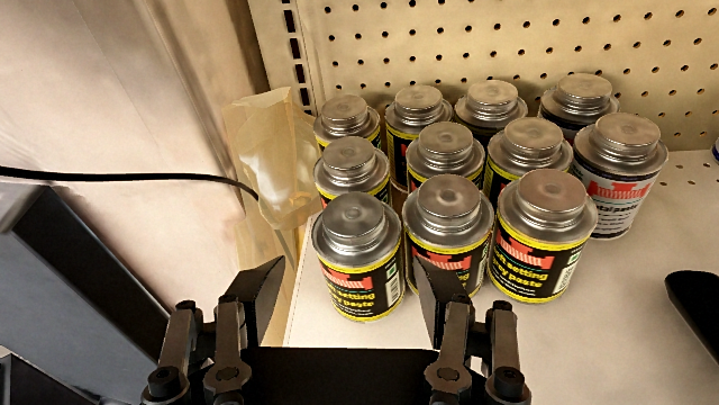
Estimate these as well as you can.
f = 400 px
For the next grasp on the dark label can at 533,248, shift left or shift right?
Answer: right
Looking at this photo, what's the depth of the dark label can at 533,248? (in inches) Leave out the unit.
Answer: 10.9
Does aligning the hand with point 16,209 involve moving right? Reply YES or NO.
Answer: NO
How far ahead of your fingertips is point 713,242, counting only the way the gripper faces? (in inches) Leave out the unit.
Answer: 5.2
